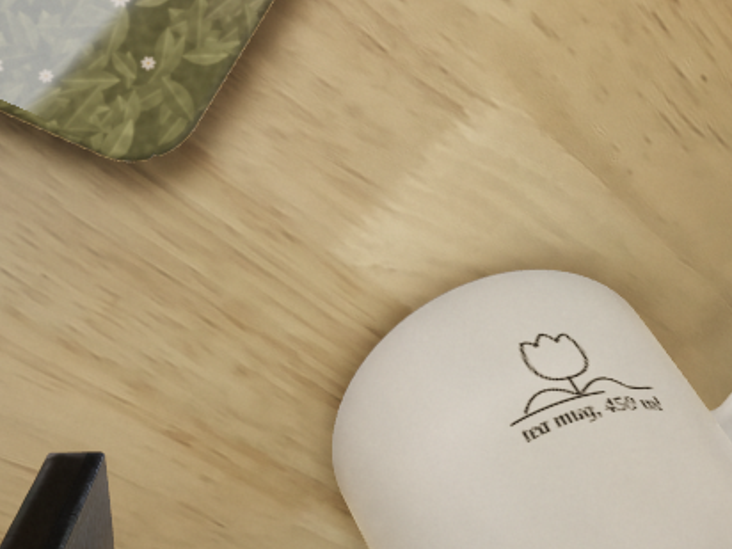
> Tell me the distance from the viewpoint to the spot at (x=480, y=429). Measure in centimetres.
approximately 27.3 cm
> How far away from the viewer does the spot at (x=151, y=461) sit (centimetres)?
approximately 30.8 cm
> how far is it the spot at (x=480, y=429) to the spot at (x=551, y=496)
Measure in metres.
approximately 0.025 m
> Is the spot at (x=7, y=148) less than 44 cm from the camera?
yes
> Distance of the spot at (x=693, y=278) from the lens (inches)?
approximately 13.0 in
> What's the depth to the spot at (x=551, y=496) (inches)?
approximately 10.0 in
